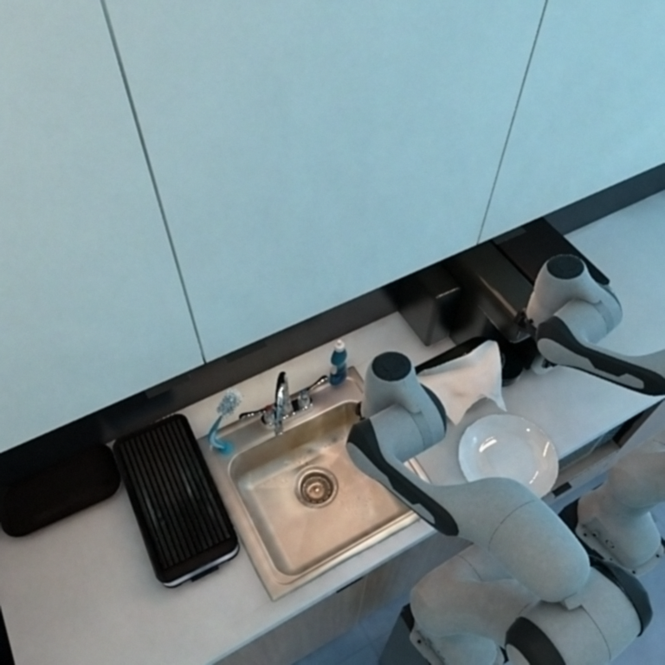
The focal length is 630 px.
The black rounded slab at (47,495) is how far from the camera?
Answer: The black rounded slab at (47,495) lies at roughly 160 cm from the camera.
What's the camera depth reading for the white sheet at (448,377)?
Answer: From the lens, the white sheet at (448,377) is about 156 cm away.
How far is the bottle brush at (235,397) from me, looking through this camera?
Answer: The z-distance from the camera to the bottle brush at (235,397) is 150 cm.
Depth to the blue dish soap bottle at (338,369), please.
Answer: The camera sees the blue dish soap bottle at (338,369) at a depth of 172 cm.
